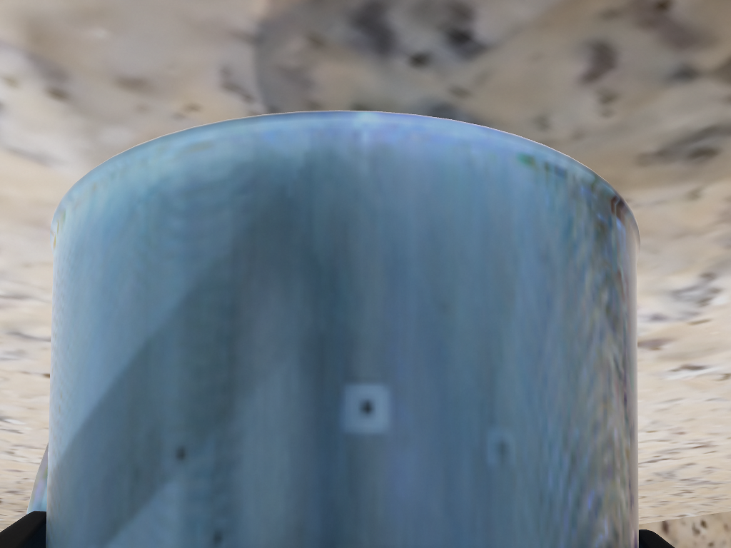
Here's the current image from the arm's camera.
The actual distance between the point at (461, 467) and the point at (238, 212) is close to 32 millimetres.
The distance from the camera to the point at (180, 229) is 86 millimetres.
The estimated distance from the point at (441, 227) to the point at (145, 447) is 35 millimetres.
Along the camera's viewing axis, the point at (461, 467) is 78 millimetres out.
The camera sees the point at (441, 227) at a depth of 84 millimetres.
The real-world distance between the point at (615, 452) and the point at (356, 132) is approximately 43 millimetres.
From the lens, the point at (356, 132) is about 86 millimetres away.
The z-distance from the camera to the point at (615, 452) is 90 millimetres.
